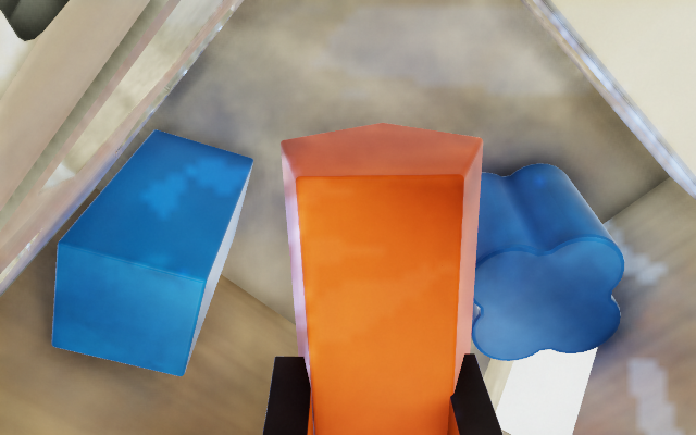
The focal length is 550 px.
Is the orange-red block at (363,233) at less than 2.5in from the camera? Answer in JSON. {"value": false}
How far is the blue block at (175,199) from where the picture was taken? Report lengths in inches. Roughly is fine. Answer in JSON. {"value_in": 5}
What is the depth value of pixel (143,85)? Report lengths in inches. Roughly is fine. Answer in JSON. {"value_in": 3}
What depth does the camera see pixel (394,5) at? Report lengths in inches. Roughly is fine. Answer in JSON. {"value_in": 5}
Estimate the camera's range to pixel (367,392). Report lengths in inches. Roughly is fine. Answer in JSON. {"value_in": 4}
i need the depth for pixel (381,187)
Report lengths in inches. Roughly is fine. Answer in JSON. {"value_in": 3}
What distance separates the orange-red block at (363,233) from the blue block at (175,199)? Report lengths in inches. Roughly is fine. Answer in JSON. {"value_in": 2}
